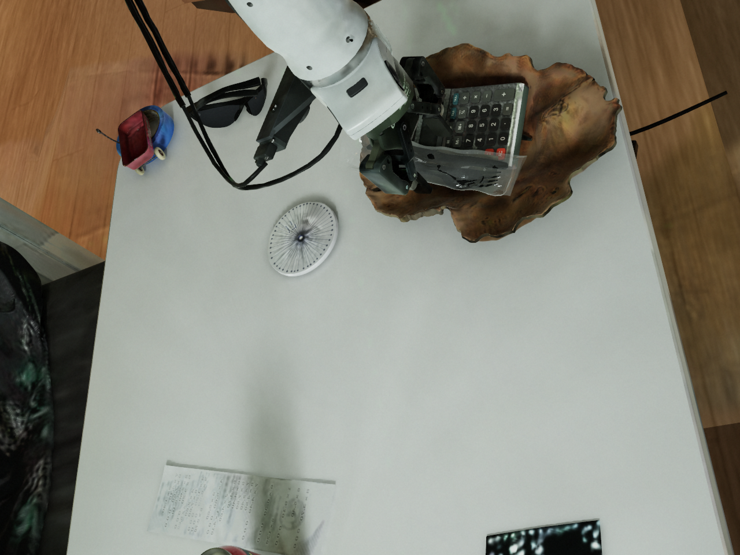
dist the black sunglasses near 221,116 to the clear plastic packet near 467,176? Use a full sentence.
Measured point to point, the black sunglasses near 221,116 and the clear plastic packet near 467,176 are 479 mm apart.
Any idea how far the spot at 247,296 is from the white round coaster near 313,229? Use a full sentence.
The direct distance between the spot at 247,296 and the white round coaster near 313,229 works out to 121 mm.
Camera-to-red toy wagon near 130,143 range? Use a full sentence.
The red toy wagon near 130,143 has a depth from the camera of 1366 mm.
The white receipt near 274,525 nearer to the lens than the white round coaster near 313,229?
yes
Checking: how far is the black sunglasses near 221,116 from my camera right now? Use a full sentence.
From where the picture was taken, the black sunglasses near 221,116 are about 1311 mm away.
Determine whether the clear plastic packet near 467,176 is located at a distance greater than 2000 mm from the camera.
no
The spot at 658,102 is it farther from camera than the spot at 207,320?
yes
